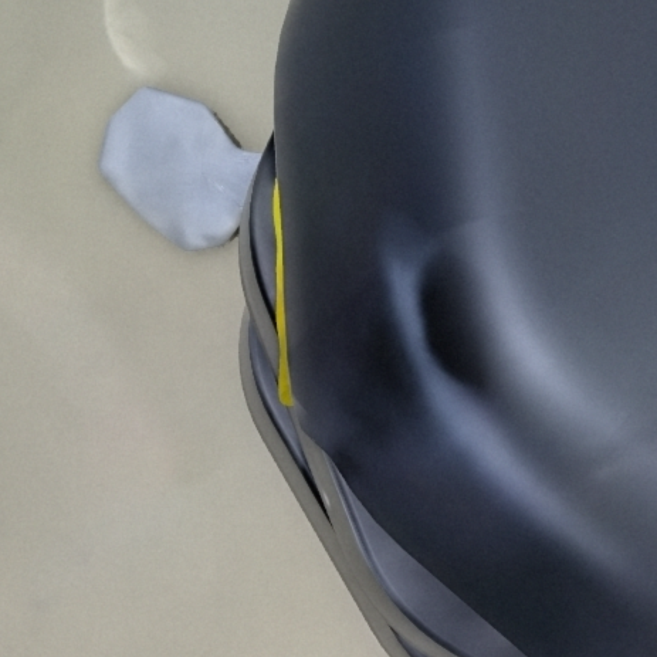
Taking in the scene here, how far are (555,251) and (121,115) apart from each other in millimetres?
323

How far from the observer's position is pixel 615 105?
0.523 m

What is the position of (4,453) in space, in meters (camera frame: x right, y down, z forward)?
(-0.151, 0.058, 0.748)

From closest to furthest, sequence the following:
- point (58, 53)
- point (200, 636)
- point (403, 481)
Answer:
point (403, 481) < point (200, 636) < point (58, 53)

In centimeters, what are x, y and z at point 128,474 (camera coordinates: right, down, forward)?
(-9.3, 6.8, 75.0)

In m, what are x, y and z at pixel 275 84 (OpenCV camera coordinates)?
(-0.020, -0.091, 0.601)

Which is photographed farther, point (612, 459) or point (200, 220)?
point (200, 220)

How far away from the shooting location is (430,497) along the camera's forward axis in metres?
0.542

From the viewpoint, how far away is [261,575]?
2.442 feet

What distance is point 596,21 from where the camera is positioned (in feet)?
1.733

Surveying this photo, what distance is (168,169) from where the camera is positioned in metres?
0.761

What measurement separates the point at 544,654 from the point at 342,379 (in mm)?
117

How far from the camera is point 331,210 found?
1.844ft

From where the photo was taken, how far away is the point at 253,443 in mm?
756

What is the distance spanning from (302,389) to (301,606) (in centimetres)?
19.9

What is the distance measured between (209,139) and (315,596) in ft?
0.721

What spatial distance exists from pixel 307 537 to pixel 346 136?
0.253 metres

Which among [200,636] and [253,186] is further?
[200,636]

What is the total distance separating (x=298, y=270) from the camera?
0.578m

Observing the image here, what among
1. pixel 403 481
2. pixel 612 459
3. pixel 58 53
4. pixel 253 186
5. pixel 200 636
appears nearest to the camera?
pixel 612 459

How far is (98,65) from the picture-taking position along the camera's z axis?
0.785m

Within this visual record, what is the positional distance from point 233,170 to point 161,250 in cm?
5.5

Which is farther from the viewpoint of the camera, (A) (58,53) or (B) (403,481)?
(A) (58,53)
